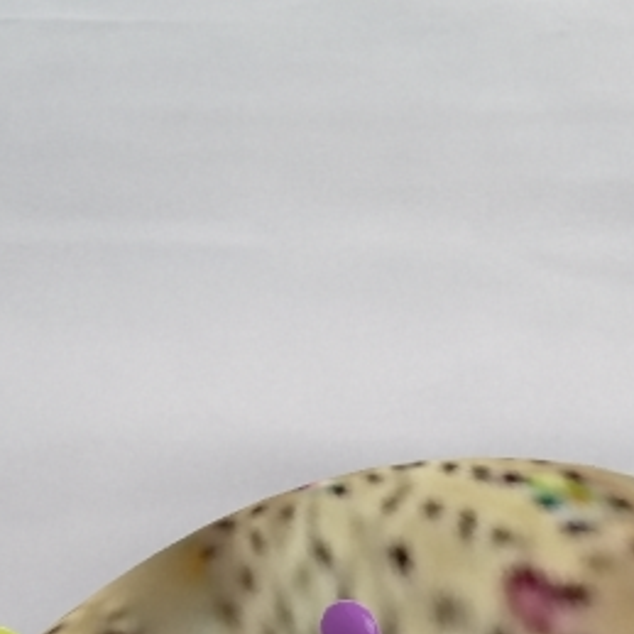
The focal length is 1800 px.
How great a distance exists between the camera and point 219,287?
193 mm

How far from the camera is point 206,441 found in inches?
6.87

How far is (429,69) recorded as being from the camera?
0.22 m

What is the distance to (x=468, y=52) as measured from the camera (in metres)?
0.23

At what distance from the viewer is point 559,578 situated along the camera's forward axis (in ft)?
0.39

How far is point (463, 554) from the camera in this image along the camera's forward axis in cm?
12.1

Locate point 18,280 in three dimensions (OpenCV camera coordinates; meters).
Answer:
(-0.032, -0.004, 0.196)

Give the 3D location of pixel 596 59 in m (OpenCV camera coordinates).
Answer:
(0.035, -0.032, 0.223)

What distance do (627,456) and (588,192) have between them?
0.04 metres

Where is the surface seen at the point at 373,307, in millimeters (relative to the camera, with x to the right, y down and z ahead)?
(6, -1, 189)

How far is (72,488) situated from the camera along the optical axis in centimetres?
17.1

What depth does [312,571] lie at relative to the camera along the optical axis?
12.0 cm

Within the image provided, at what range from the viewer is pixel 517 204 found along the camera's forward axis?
20.1cm
